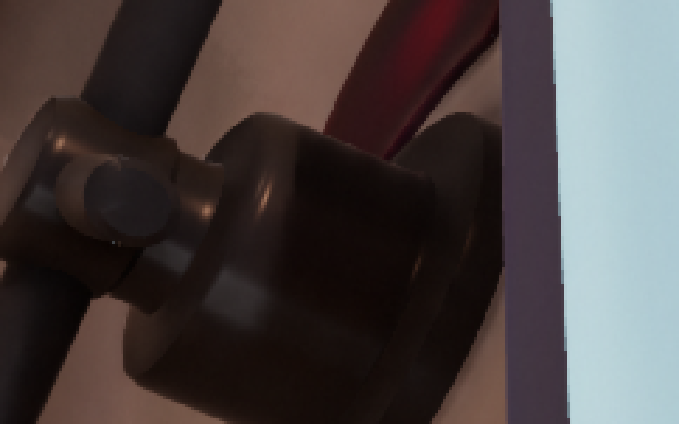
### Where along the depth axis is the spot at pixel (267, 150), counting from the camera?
0.368 m

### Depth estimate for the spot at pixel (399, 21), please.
0.447 m

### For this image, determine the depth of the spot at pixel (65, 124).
0.367 m

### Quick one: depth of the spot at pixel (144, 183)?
0.342 m

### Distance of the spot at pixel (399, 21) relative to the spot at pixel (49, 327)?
0.097 m

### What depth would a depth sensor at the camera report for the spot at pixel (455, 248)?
0.361 m

